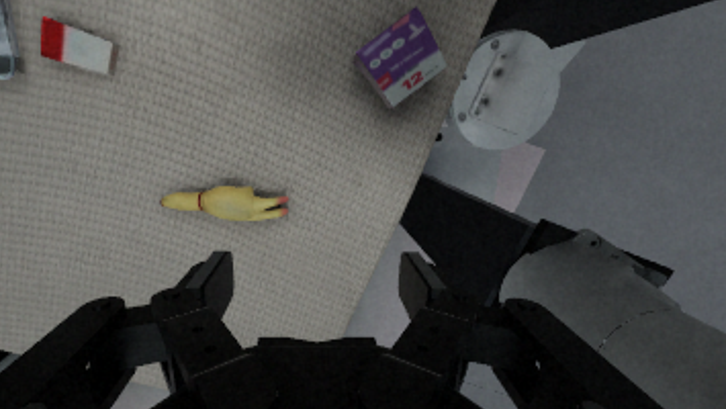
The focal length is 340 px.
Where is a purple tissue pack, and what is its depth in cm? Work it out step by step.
Position in the image: (397, 68)
Endpoints: (382, 32), (423, 85)
Apparent span = sqrt((423 - 382)^2 + (85 - 32)^2) = 67 px
True span: about 6.6 cm
Depth = focal length * true span / apparent span = 340 * 6.6 / 67 = 33.5 cm
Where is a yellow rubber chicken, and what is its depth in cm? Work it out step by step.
Position in the image: (223, 205)
Endpoints: (161, 203), (282, 203)
Apparent span = 282 - 161 = 121 px
True span: about 14.2 cm
Depth = focal length * true span / apparent span = 340 * 14.2 / 121 = 39.9 cm
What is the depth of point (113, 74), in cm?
36.4
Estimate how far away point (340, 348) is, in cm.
8.4
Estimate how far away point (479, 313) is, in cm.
10.8
